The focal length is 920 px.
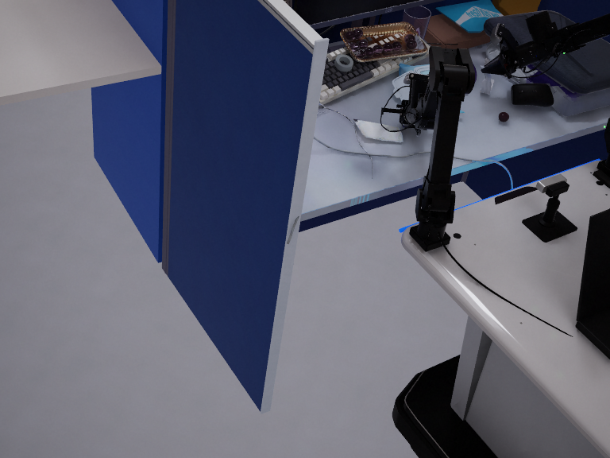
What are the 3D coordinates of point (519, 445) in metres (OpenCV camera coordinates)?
(0.539, 0.545, 2.309)

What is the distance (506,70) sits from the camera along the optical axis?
7.877ft

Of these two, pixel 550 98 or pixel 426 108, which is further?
pixel 550 98

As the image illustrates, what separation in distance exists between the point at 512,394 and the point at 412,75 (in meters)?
0.838

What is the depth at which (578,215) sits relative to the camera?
222.2 cm

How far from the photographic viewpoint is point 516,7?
2.862 meters

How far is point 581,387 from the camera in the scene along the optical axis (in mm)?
1808

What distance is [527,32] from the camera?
2.624 m

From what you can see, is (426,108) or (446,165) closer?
(446,165)

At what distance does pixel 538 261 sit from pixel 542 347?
26.8cm

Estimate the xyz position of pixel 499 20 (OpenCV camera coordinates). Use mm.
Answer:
(563, -605, 2658)

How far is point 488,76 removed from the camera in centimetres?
251.7

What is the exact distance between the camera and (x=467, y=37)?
2719mm

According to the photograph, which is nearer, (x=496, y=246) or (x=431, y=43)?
(x=496, y=246)

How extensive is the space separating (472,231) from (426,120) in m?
0.282

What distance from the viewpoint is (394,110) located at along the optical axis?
2.346 meters

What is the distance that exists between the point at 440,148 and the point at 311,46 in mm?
377
